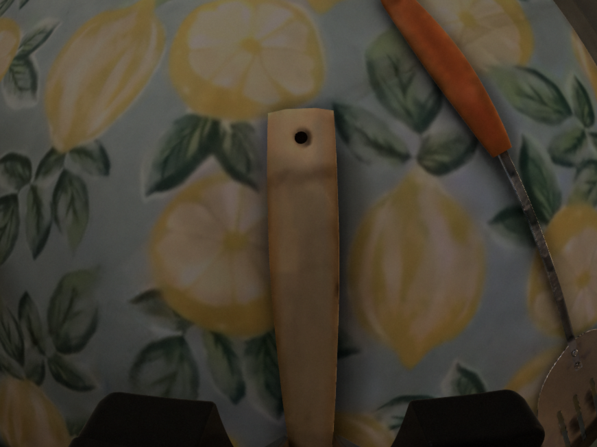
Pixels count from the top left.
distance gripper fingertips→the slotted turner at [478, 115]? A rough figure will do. The fingertips are 7 inches from the slotted turner at [478, 115].
